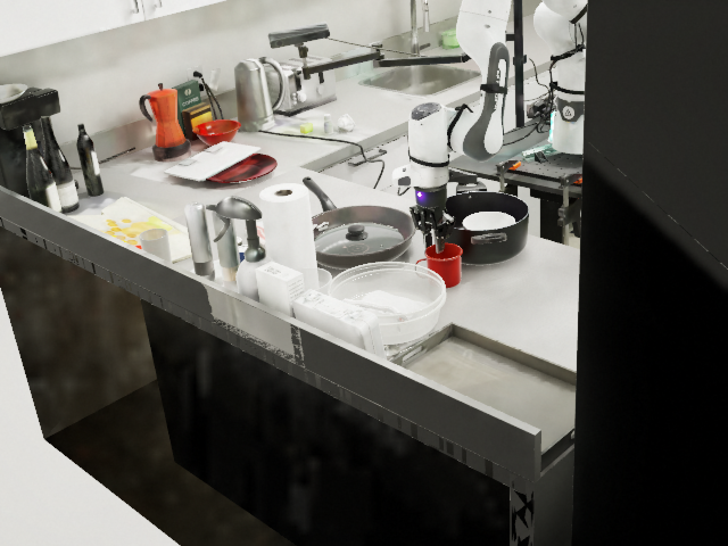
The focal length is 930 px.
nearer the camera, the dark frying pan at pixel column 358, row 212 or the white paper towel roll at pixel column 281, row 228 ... white paper towel roll
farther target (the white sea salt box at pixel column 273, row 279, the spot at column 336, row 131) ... spot at column 336, row 131
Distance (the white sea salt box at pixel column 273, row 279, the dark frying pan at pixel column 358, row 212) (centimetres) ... 64
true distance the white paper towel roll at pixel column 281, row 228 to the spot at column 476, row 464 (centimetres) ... 70
